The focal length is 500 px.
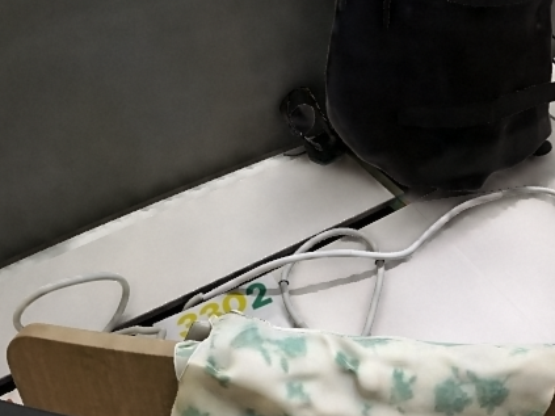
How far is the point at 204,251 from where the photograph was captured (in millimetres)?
545

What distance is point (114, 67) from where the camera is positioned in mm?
492

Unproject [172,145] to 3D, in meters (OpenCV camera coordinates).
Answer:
(-0.127, -0.075, 0.592)

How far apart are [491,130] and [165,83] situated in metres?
0.374

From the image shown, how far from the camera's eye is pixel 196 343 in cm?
17.6

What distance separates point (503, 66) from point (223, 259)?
38.5cm

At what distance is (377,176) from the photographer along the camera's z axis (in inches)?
24.43

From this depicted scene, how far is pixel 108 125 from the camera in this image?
53.0 cm

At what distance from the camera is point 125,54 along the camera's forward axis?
48.9 centimetres

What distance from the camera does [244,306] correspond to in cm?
48.4

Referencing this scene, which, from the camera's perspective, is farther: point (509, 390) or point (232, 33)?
point (232, 33)

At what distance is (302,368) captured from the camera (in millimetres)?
158

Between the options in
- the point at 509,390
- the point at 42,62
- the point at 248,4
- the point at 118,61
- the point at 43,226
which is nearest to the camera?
the point at 509,390

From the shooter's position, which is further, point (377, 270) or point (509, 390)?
point (377, 270)

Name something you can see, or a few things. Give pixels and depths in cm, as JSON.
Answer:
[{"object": "black backpack", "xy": [453, 19], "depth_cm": 48.2}]

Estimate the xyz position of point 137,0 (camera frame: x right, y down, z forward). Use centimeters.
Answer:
(-14.5, -20.3, 45.8)

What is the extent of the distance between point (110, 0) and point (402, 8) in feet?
0.978

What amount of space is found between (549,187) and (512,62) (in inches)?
7.01
